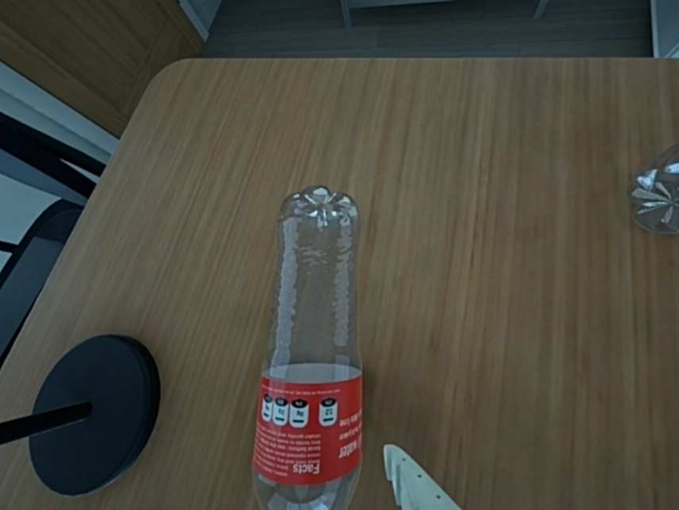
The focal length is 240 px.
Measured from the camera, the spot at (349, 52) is 1.283 meters away.
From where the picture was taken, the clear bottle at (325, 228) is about 0.156 meters away.
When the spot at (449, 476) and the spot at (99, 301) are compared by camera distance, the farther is the spot at (99, 301).
